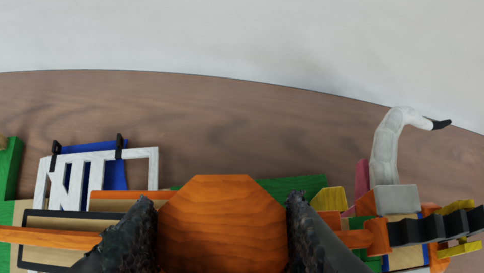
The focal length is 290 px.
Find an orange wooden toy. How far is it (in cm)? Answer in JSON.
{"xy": [245, 234], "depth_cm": 8.7}
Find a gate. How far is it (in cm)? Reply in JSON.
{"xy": [55, 170], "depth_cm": 29.9}
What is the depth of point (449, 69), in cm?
26.6
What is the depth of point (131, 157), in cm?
30.8
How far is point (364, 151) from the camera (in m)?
0.339
